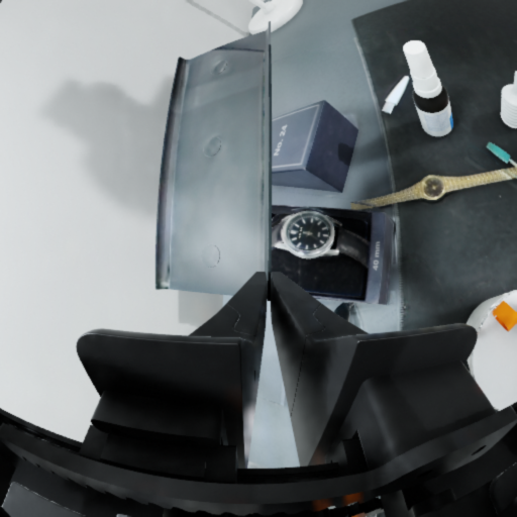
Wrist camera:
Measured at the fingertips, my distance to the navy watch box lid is 7.2in.
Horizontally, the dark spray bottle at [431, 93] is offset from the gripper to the right.
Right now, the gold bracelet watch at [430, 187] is 7.4in from the gripper tips.
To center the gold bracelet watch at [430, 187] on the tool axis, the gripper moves 6.0in right and 1.2in up.
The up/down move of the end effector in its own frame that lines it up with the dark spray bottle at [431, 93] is 4.4in up.
